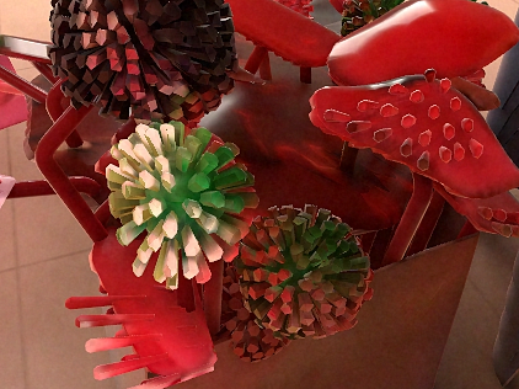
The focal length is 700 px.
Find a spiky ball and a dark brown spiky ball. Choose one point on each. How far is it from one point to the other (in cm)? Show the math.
Spiky ball: pixel (287, 255), depth ~ 45.4 cm
Dark brown spiky ball: pixel (154, 22), depth ~ 40.7 cm
Difference across the image ~ 16.7 cm
Depth difference = 45.4 - 40.7 = 4.7 cm
Straight-line distance = sqrt(difference across the image**2 + depth difference**2) = sqrt(16.7**2 + 4.7**2) = 17.3 cm
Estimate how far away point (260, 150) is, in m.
0.600
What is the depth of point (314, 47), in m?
0.601
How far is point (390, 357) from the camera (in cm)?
60.5
